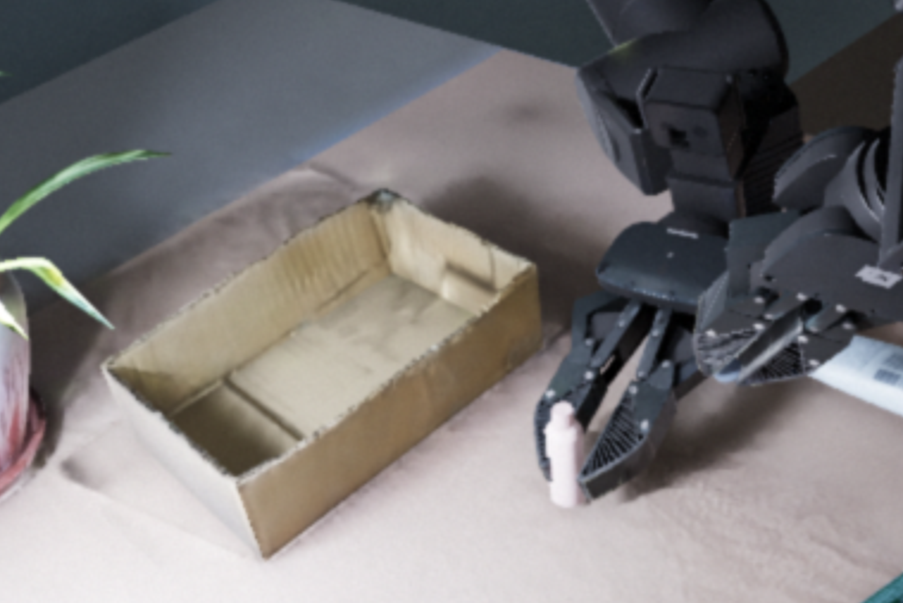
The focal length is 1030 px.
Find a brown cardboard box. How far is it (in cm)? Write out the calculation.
Location: (256, 368)
Edge pixels: (169, 473), (476, 236)
Apparent span = √((476 - 169)² + (473 - 236)²) = 388 px
True span ≈ 27.0 cm
Distance = focal length × true span / apparent span = 1030 × 27.0 / 388 = 71.7 cm
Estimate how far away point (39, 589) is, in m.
0.659
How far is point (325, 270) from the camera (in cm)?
79.2
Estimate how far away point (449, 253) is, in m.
0.752
